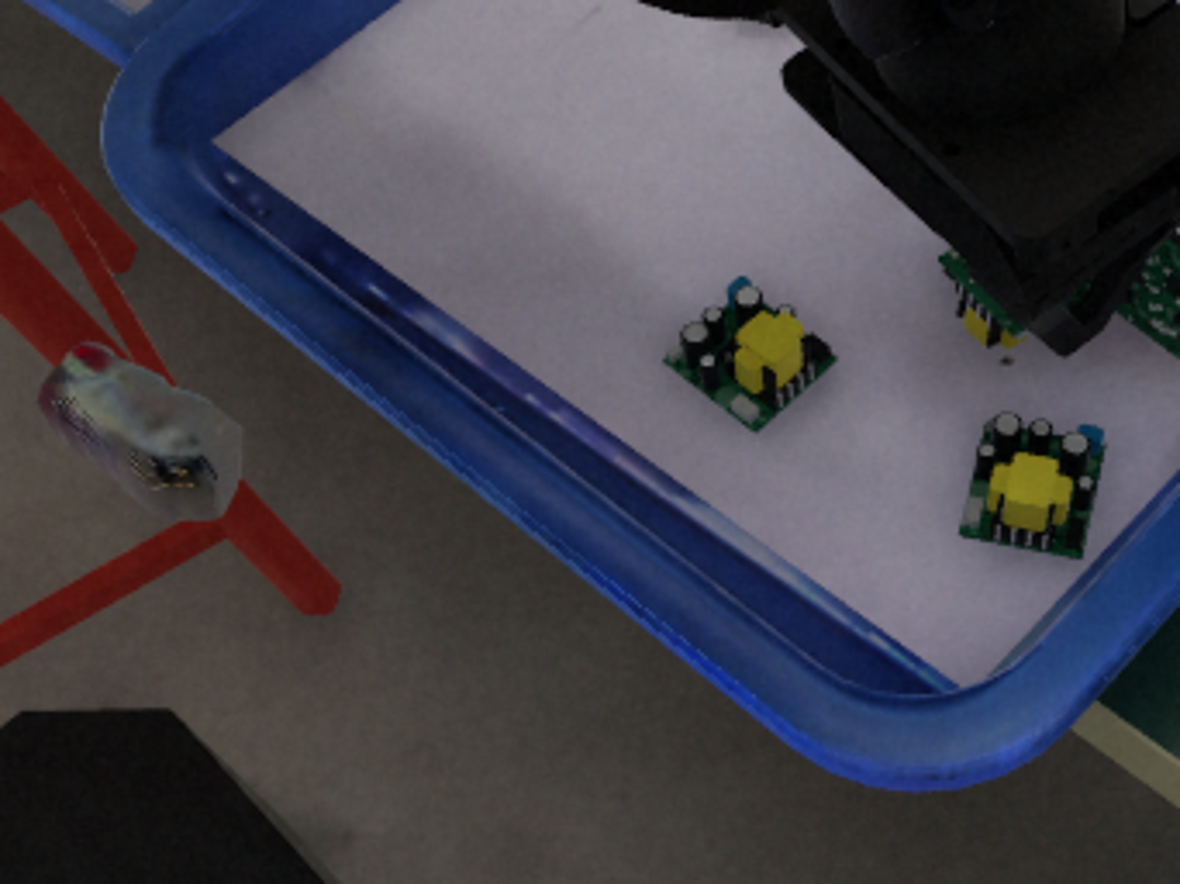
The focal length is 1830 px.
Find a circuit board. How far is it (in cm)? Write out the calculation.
Position in the image: (1033, 478)
Endpoints: (1020, 548), (1047, 421)
Size in the image = sqrt((1047 - 1020)^2 + (548 - 421)^2) = 130 px
Real size: about 3.4 cm
Depth = focal length * real size / size in the image = 1830 * 3.4 / 130 = 47.9 cm
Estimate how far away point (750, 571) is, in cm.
48.6
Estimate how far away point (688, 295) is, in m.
0.511
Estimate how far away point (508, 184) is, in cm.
53.3
